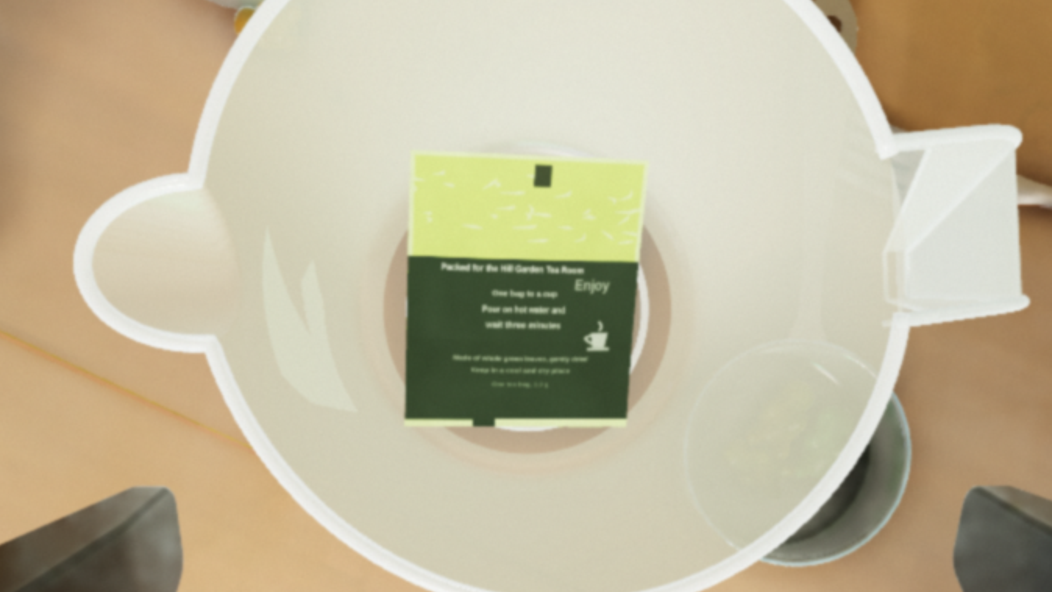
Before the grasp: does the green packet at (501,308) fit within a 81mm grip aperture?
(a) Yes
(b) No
a
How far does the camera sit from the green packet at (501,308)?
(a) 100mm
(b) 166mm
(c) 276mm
c
